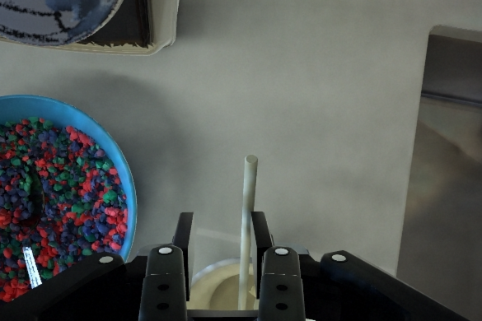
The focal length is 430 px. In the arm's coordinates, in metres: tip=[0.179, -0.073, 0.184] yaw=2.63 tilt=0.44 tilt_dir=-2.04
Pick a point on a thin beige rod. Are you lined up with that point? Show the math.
Thin beige rod: at (242, 292)
Where the gripper would land: (230, 236)
Error right in the image ≈ 0.009 m
Error up in the image ≈ -0.035 m
Image right, in the arm's axes = (cos(yaw), sin(yaw)) = (cos(2.63), sin(2.63)) = (-0.872, 0.490)
Image up, in the arm's axes = (-sin(yaw), cos(yaw)) = (-0.490, -0.872)
Move = error right × image right + error up × image up = 0.009 × (-0.872, 0.490) + (-0.035) × (-0.490, -0.872) = (0.009, 0.035) m
Target = tip + move = (0.179, -0.073) + (0.009, 0.035) = (0.188, -0.038) m
Distance to move = √(0.009² + 0.035²) = 0.036 m
Lined up (within 0.02 m)? 0.036 ≥ 0.02, so no
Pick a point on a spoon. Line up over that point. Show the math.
Spoon: at (35, 198)
Where the gripper would land: (230, 236)
Error right in the image ≈ -0.151 m
Error up in the image ≈ 0.029 m
Image right, in the arm's axes = (cos(yaw), sin(yaw)) = (cos(2.63), sin(2.63)) = (-0.872, 0.490)
Image up, in the arm's axes = (-sin(yaw), cos(yaw)) = (-0.490, -0.872)
Move = error right × image right + error up × image up = -0.151 × (-0.872, 0.490) + 0.029 × (-0.490, -0.872) = (0.117, -0.099) m
Target = tip + move = (0.179, -0.073) + (0.117, -0.099) = (0.296, -0.172) m
Distance to move = √(0.117² + (-0.099)²) = 0.153 m
Lined up before moving (within 0.02 m)? 0.153 ≥ 0.02, so no
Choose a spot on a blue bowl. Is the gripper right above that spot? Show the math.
Blue bowl: at (8, 109)
Where the gripper would land: (230, 236)
Error right in the image ≈ -0.167 m
Error up in the image ≈ 0.095 m
Image right, in the arm's axes = (cos(yaw), sin(yaw)) = (cos(2.63), sin(2.63)) = (-0.872, 0.490)
Image up, in the arm's axes = (-sin(yaw), cos(yaw)) = (-0.490, -0.872)
Move = error right × image right + error up × image up = -0.167 × (-0.872, 0.490) + 0.095 × (-0.490, -0.872) = (0.099, -0.165) m
Target = tip + move = (0.179, -0.073) + (0.099, -0.165) = (0.278, -0.238) m
Distance to move = √(0.099² + (-0.165)²) = 0.192 m
Lined up (within 0.02 m)? 0.192 ≥ 0.02, so no
